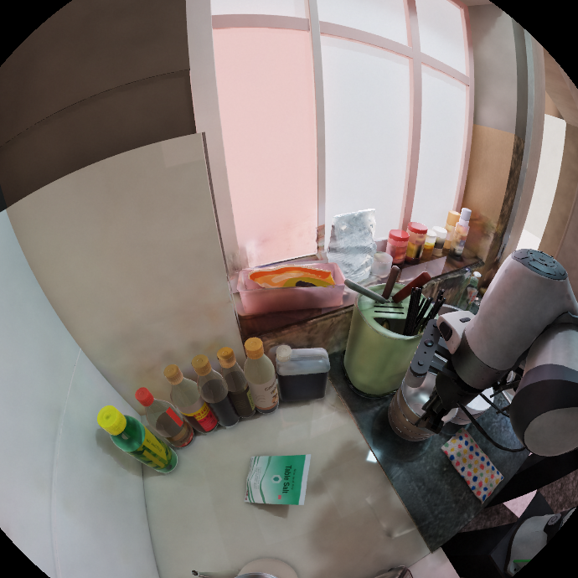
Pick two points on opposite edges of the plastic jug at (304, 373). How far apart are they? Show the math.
Real span ≈ 11.3 cm
Edge pixels: (277, 376), (328, 372)
Span in pixels = √((328 − 277)² + (376 − 372)²) = 51 px
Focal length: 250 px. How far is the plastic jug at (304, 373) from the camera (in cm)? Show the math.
Distance = focal length × real span / span in pixels = 250 × 11.3 / 51 = 55.4 cm
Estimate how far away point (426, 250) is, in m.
0.77
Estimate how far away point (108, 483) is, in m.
0.30
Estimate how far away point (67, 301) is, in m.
0.33
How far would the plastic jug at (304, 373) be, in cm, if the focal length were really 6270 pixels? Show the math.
Distance = focal length × real span / span in pixels = 6270 × 11.3 / 51 = 1389.2 cm
